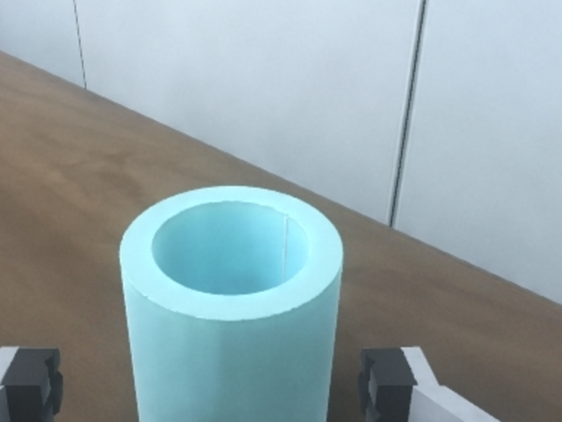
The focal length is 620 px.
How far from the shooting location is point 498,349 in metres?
0.262

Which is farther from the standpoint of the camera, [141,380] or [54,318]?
[54,318]

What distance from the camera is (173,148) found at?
397mm

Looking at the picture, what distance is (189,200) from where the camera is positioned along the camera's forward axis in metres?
0.197

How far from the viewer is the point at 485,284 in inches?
11.63

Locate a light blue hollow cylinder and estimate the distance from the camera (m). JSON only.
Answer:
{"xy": [259, 383], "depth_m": 0.166}

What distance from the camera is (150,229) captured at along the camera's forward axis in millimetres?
183

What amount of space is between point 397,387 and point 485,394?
10.6 cm

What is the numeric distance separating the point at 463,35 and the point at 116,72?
1.225 feet

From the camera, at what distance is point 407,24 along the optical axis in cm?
35.8

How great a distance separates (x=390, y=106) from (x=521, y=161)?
0.086m

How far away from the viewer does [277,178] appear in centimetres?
37.0

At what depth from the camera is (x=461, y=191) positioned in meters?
0.373

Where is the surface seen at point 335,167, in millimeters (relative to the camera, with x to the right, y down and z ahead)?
(37, -31, 441)

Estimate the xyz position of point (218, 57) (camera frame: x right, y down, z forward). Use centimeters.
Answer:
(-4.9, -12.1, 48.4)

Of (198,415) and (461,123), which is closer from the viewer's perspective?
(198,415)

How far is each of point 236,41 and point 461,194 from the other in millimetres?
201

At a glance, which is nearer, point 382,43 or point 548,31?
point 548,31
